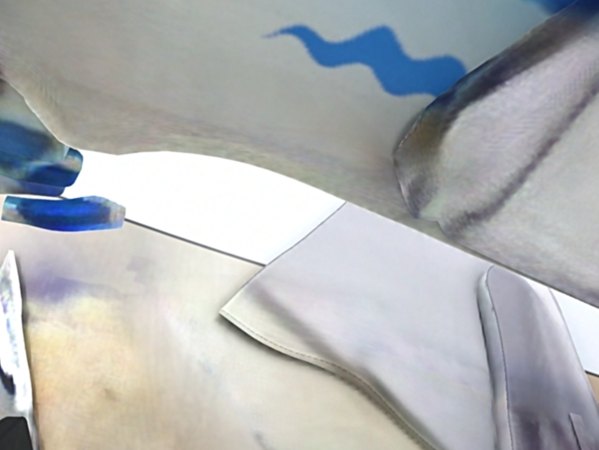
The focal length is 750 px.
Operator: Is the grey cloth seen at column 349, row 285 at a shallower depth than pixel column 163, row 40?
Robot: no
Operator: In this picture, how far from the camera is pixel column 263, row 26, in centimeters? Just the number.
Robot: 11.4
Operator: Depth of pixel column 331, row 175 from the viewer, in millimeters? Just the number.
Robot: 130
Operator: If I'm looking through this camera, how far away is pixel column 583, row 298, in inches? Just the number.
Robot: 5.7
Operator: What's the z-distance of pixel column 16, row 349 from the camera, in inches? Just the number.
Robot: 9.7
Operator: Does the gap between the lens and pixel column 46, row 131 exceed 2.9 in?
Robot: yes
